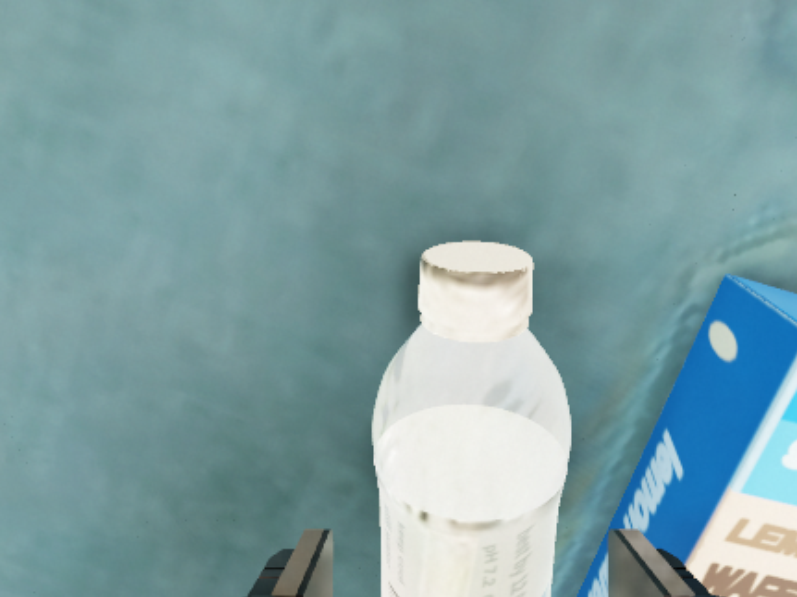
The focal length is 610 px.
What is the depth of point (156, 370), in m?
0.21
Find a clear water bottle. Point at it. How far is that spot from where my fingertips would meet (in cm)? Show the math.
Where the fingertips would meet: at (470, 563), depth ≈ 16.1 cm
Clear water bottle: at (494, 514), depth ≈ 15.7 cm
Ahead = object depth - fingertip depth = 15.7 - 16.1 = -0.4 cm
Right of the fingertips ≈ 0.6 cm
Down from the fingertips ≈ -1.4 cm
Total distance = sqrt(ahead^2 + right^2 + down^2) = sqrt((-0.4)^2 + 0.6^2 + (-1.4)^2) = 1.6 cm
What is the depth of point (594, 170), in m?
0.18
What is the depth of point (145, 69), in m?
0.18
